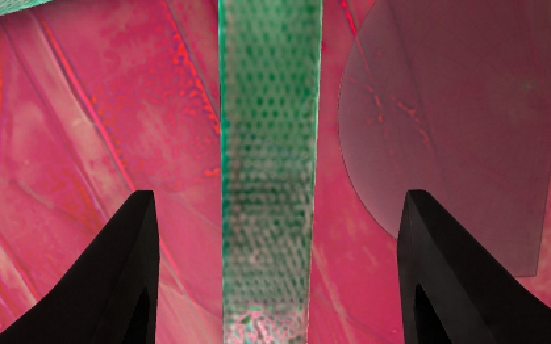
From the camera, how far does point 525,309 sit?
8.6 centimetres

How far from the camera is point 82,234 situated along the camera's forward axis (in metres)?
0.206

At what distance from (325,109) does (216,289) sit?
0.200 ft

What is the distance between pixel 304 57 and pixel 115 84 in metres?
0.085

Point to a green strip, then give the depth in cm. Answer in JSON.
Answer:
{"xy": [251, 62], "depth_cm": 11.4}

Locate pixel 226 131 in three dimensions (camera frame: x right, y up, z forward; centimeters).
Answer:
(-0.8, 0.6, 11.9)

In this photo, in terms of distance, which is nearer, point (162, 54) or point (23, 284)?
point (162, 54)

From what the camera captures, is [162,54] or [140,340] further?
[162,54]

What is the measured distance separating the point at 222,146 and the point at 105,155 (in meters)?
0.083

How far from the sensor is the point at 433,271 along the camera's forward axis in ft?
0.341

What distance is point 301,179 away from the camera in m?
0.123

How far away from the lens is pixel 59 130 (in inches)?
7.55

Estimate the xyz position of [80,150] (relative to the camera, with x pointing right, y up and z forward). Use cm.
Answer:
(-4.9, 0.6, 19.4)

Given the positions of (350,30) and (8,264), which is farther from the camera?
(8,264)

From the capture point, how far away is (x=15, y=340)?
0.259 ft

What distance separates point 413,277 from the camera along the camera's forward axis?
0.116m

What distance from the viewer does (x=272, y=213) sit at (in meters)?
0.125
